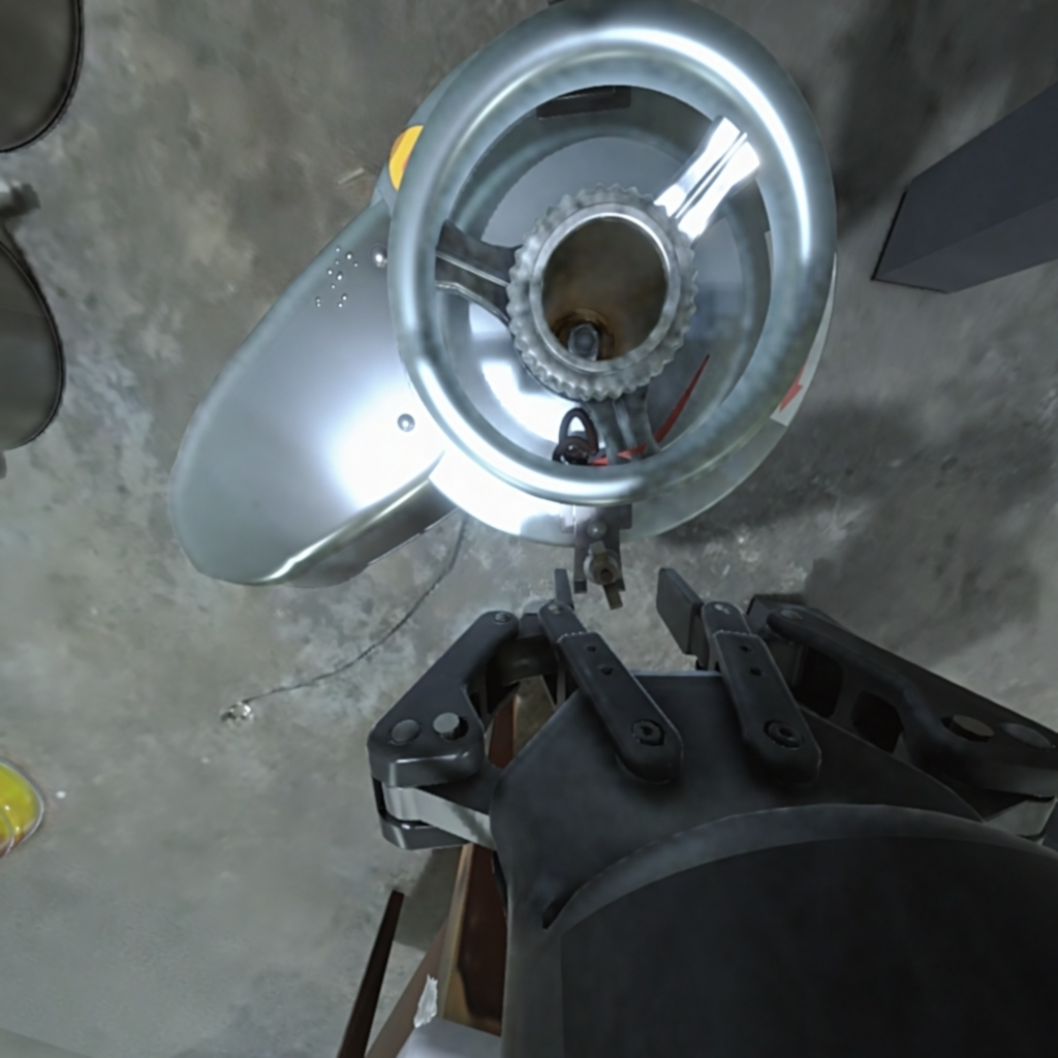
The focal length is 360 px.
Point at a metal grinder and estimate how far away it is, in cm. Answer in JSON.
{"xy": [495, 178], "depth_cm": 15.1}
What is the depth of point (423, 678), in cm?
9.0
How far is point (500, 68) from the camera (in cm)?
10.8
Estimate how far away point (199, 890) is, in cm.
94.2
